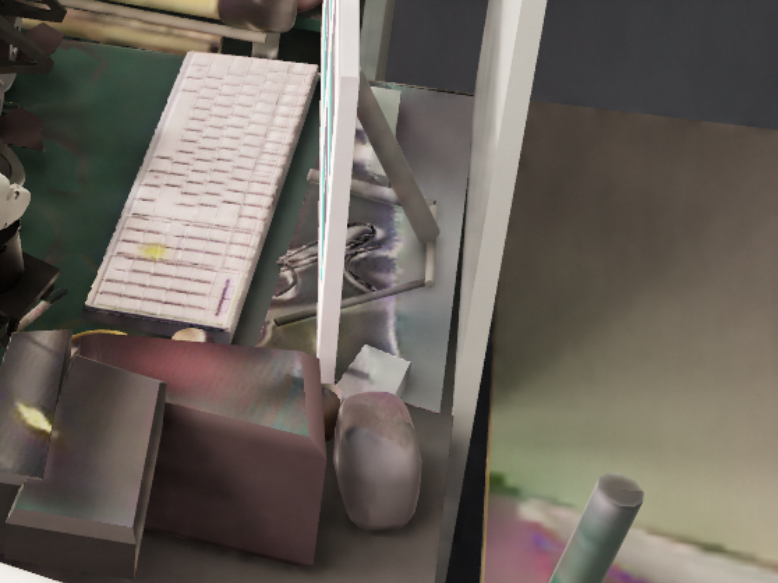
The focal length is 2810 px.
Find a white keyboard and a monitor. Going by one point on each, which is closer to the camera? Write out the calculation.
White keyboard: at (204, 131), depth ~ 283.6 cm
Monitor: at (336, 102), depth ~ 232.7 cm
Depths: 232.7 < 283.6
Closer to the camera: monitor
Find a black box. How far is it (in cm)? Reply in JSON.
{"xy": [148, 460], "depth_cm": 224.4}
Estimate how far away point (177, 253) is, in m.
2.687
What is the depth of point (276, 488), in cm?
234.8
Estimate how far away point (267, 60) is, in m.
2.935
